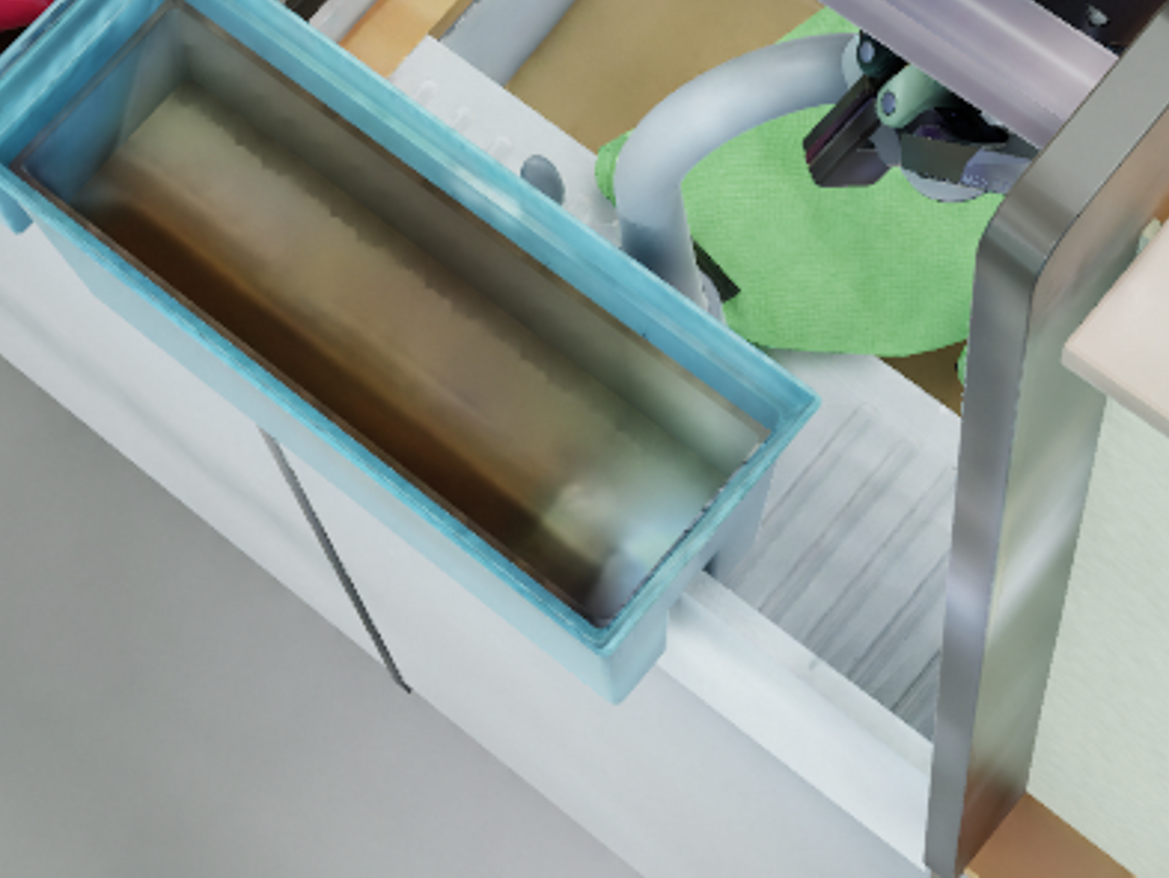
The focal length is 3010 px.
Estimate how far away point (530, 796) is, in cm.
157.1
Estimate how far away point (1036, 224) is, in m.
0.496
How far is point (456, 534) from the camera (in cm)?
85.8
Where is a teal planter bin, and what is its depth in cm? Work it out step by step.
Pixel: (260, 257)
Endpoints: (50, 24), (734, 565)
Size in the image = √((734 − 50)² + (565 − 24)²) = 872 px
Real size ≈ 26.8 cm
Distance from the camera = focal length × real size / size in the image = 3010 × 26.8 / 872 = 92.5 cm
